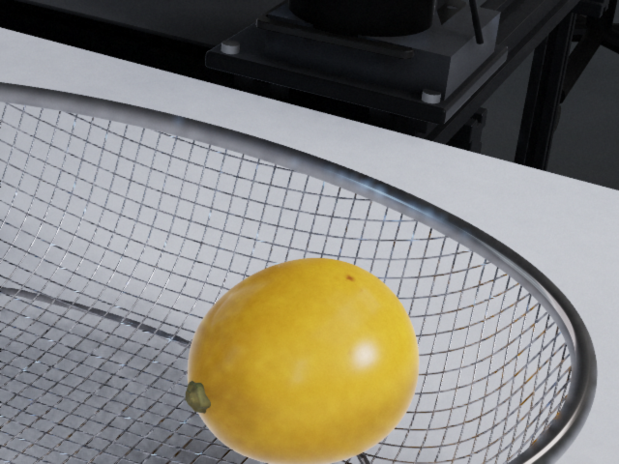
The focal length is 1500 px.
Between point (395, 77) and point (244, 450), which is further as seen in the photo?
point (395, 77)

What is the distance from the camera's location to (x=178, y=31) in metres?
0.77

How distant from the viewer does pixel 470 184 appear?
0.66m

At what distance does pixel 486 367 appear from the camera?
1.694 ft

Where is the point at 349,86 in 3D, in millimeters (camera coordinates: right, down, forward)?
(19, -69, 707)

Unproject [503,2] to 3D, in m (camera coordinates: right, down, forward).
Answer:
(0.115, -0.136, 0.889)

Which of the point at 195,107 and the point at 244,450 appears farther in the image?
the point at 195,107

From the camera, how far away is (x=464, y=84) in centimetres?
72.6

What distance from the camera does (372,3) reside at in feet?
2.29

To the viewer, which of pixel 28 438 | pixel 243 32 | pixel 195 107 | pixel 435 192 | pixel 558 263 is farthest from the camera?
pixel 243 32

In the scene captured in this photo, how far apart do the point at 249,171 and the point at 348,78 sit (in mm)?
97

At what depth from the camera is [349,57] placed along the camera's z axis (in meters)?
0.71

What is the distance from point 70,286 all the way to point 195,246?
0.06 m

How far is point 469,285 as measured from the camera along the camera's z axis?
1.871ft

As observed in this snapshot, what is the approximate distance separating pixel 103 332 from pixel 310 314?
11.4 centimetres

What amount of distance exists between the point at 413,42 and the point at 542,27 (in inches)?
9.26

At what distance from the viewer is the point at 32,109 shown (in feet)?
2.23
